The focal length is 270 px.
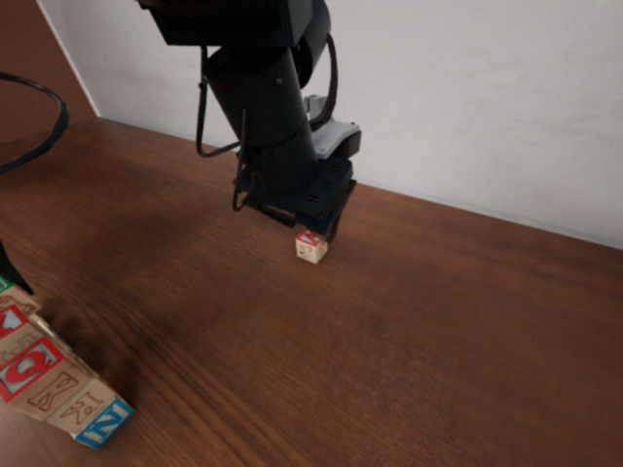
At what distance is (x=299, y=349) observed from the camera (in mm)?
258

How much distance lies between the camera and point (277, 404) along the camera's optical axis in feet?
0.730

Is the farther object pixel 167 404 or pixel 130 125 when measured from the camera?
pixel 130 125

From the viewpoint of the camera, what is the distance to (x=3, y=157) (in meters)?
0.645

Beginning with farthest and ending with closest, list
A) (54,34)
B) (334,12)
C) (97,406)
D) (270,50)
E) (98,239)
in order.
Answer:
1. (54,34)
2. (98,239)
3. (334,12)
4. (97,406)
5. (270,50)

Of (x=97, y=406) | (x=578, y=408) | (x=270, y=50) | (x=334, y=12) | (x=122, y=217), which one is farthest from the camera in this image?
(x=122, y=217)

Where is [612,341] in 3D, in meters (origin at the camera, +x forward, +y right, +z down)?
(0.254, 0.283, 0.101)

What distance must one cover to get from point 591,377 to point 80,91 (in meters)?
1.238

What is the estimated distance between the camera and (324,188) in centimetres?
23.6

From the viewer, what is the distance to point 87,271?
1.133 ft

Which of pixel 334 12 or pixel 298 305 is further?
pixel 334 12

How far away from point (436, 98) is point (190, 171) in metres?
0.461

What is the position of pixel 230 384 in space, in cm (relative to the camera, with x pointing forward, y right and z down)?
(23.5, -7.1, 13.2)

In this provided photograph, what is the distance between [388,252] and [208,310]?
0.229 meters

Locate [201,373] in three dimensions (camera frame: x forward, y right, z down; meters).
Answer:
(0.244, -0.099, 0.126)

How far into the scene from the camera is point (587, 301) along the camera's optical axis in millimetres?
289

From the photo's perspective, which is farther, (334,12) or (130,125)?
(130,125)

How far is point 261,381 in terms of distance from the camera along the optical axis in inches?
9.31

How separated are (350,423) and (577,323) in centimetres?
24.8

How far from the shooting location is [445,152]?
390 mm

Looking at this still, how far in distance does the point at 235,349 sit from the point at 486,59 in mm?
418

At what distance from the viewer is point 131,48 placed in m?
0.613

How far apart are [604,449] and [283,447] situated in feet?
0.758
